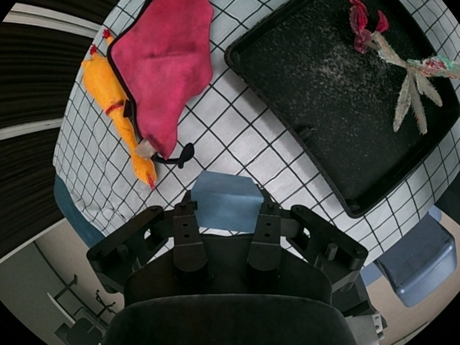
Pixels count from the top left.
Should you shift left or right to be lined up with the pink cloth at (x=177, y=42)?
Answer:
left
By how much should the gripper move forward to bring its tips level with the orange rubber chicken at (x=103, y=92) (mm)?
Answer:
about 123 mm
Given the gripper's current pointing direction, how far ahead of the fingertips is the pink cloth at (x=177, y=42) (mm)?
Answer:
about 115 mm
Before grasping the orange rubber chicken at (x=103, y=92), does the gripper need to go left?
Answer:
yep
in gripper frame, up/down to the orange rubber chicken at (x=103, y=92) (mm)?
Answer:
117 mm up
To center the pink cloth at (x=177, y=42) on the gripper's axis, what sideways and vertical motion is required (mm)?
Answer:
69 mm left, 174 mm up
